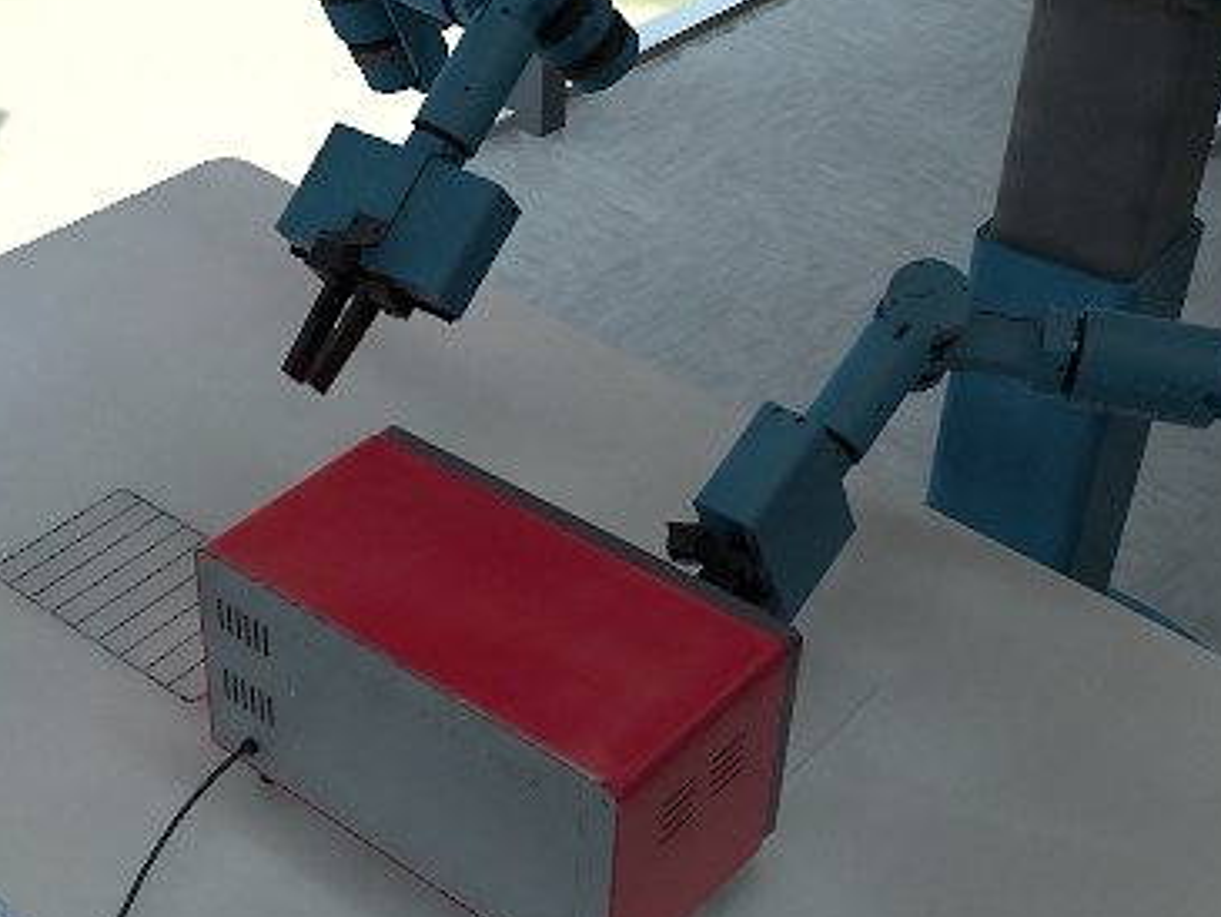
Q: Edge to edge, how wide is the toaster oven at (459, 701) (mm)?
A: 247
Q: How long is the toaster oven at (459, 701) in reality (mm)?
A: 381
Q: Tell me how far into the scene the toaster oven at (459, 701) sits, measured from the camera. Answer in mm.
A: 1180
